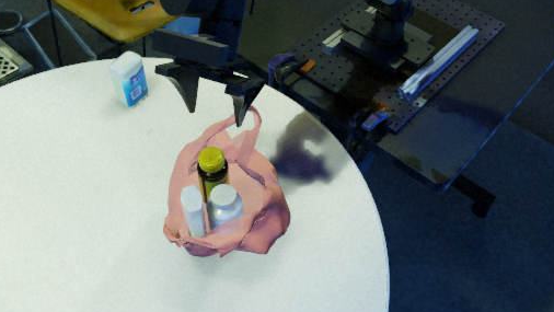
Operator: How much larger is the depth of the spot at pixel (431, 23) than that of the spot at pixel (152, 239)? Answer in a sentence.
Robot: Along the viewing axis, the spot at pixel (431, 23) lies beyond the spot at pixel (152, 239) by 32 centimetres.
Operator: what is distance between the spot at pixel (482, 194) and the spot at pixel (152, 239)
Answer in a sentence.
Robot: The straight-line distance between the spot at pixel (482, 194) and the spot at pixel (152, 239) is 159 centimetres.
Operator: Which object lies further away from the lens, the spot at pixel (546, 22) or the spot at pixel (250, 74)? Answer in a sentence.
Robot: Comparing the spot at pixel (250, 74) and the spot at pixel (546, 22), the more distant object is the spot at pixel (250, 74).
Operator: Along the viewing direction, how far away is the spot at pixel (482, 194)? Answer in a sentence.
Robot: The spot at pixel (482, 194) has a depth from the camera of 219 centimetres.
